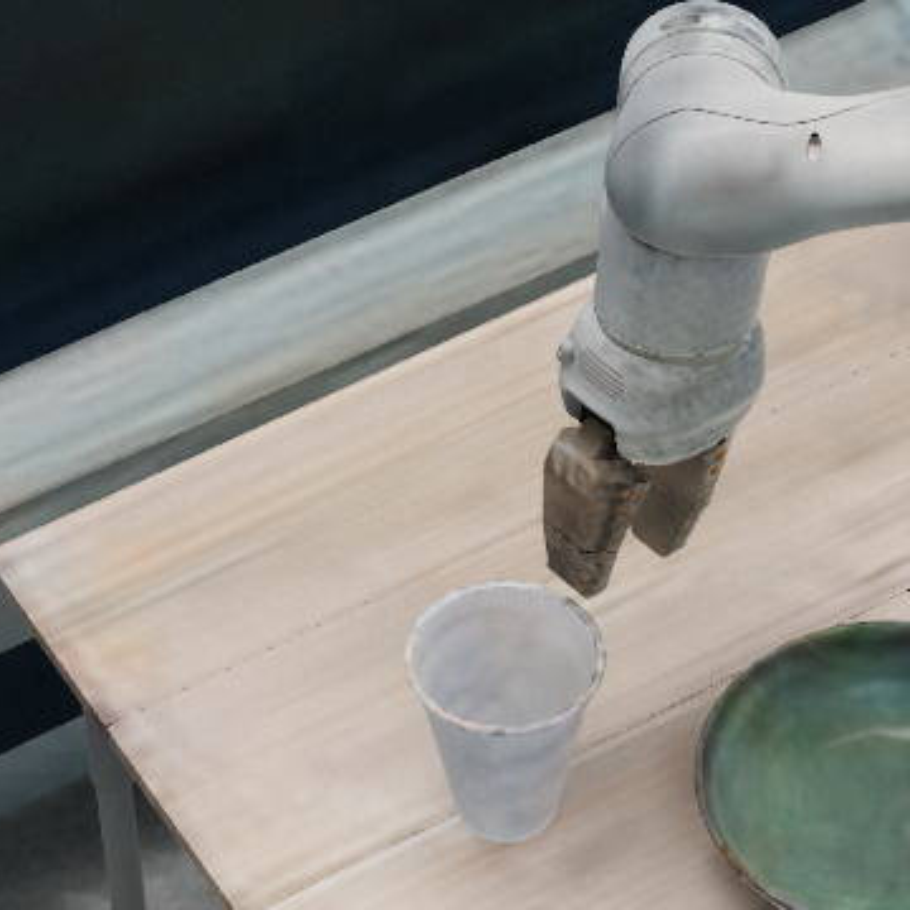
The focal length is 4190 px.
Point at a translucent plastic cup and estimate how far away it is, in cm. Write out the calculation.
Pixel: (516, 683)
Edges: (477, 584), (558, 801)
Span in pixels = √((558 - 477)² + (801 - 584)²) = 232 px
True span ≈ 12.5 cm
Depth = focal length × true span / span in pixels = 4190 × 12.5 / 232 = 225.8 cm
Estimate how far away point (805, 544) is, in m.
2.33
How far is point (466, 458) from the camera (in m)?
2.39
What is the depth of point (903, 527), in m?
2.33
